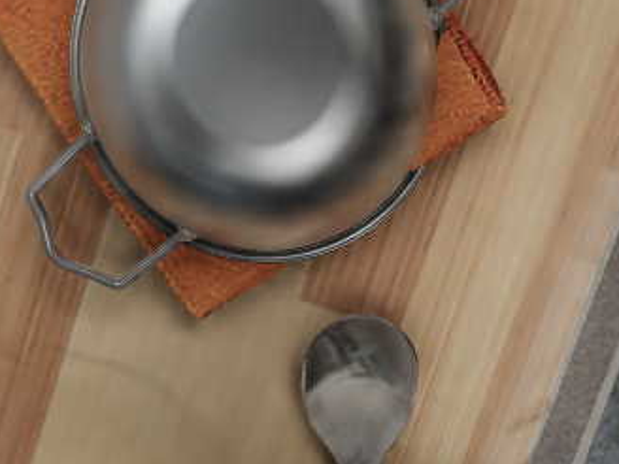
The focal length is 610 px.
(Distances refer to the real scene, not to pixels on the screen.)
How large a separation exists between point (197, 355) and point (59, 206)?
0.059 m

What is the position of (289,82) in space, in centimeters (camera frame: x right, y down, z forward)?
(-0.4, -3.2, 13.6)

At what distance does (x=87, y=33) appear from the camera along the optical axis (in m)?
0.146

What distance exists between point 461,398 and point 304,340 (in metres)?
0.050

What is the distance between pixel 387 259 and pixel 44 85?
106 millimetres

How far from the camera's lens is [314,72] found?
136 millimetres

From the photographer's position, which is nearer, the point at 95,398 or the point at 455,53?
the point at 455,53

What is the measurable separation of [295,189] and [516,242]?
0.237ft

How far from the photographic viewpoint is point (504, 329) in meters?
0.175

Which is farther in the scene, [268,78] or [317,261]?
[317,261]

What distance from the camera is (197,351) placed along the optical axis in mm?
182

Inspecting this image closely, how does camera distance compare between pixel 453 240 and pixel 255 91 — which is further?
pixel 453 240

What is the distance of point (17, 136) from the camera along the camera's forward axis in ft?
0.606

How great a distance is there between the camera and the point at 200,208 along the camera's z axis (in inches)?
5.77

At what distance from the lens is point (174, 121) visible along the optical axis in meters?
0.138

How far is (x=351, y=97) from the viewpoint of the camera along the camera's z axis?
13.7 cm

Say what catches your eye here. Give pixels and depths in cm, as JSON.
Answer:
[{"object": "spoon", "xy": [382, 368], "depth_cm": 17.5}, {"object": "silver metal pan", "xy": [246, 93], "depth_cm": 13.6}]

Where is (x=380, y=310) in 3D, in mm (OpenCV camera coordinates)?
(21, 23, 178)
